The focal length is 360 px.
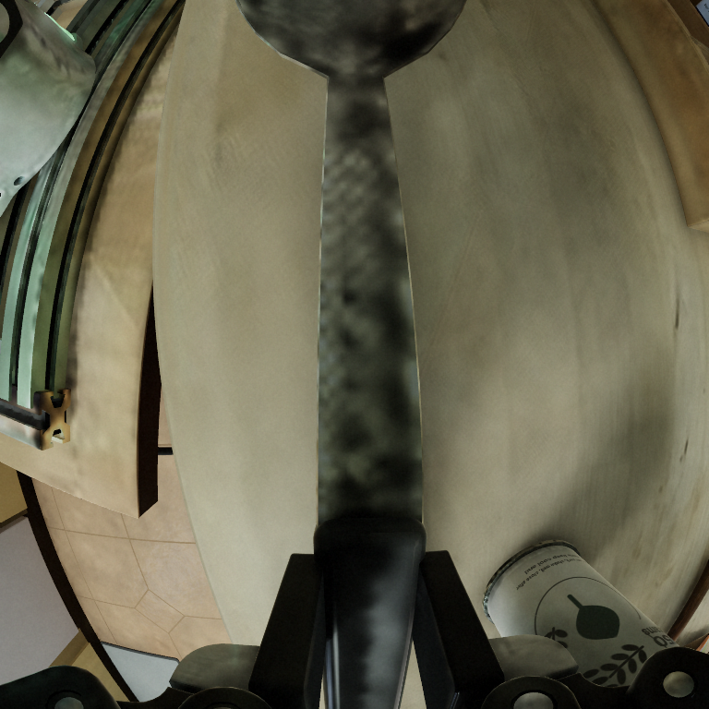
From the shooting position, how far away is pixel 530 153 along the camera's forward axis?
12.2 cm

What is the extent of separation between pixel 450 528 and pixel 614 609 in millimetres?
72

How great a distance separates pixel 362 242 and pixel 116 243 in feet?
0.741

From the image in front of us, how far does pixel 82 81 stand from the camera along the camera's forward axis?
6.00 inches

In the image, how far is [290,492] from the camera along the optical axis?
12.3 centimetres

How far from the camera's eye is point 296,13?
61 mm

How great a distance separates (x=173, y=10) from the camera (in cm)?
19.3

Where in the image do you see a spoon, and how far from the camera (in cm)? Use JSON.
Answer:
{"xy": [380, 558], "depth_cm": 6.0}

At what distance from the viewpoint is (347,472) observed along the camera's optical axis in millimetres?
65

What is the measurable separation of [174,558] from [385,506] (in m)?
1.373

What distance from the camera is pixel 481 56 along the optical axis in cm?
12.0

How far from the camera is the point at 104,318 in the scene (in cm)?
20.6

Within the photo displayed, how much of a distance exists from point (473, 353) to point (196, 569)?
134.8 cm

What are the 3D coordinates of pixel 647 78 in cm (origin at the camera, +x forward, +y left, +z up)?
(11.4, -17.0, 16.1)

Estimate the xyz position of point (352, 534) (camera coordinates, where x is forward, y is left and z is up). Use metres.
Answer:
(0.061, 0.000, -0.033)

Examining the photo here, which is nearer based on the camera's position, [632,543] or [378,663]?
[378,663]

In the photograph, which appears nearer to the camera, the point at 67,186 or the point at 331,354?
the point at 331,354
